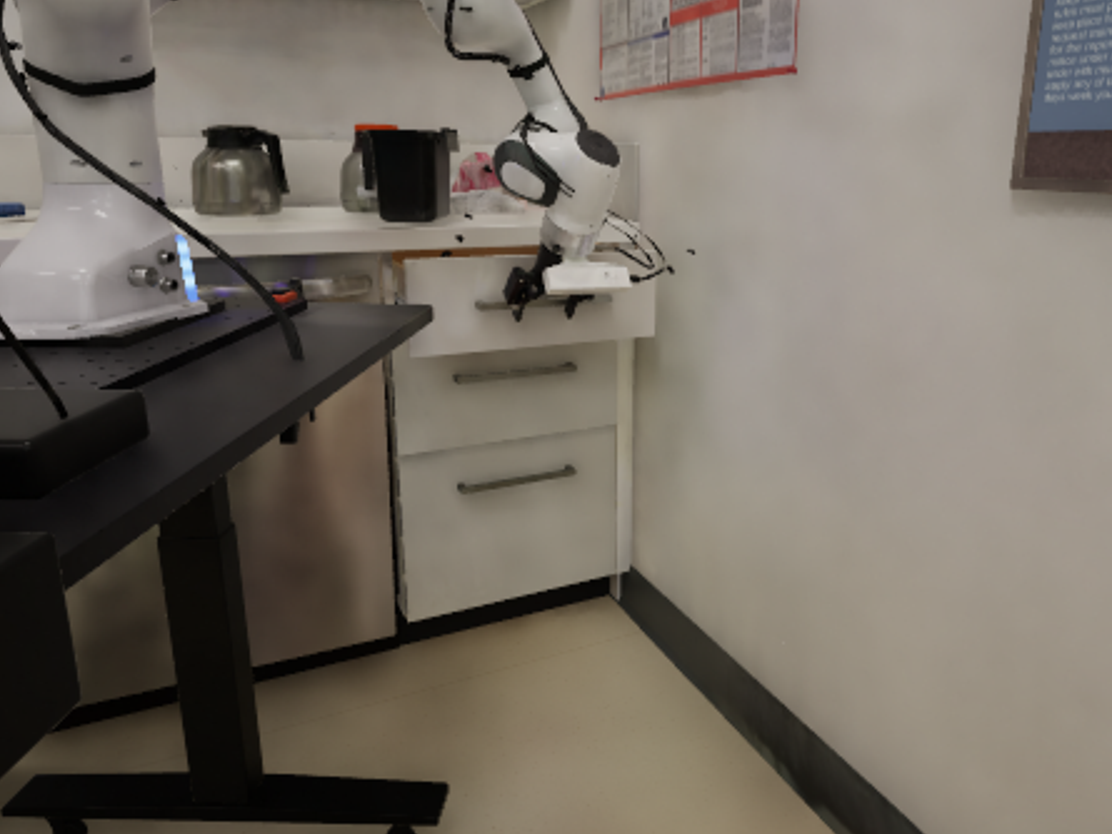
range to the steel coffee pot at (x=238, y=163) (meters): 1.60
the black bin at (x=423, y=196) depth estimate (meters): 1.52
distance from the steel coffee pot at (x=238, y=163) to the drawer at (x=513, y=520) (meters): 0.87
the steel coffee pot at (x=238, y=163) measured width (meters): 0.18
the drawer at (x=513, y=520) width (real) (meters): 0.44
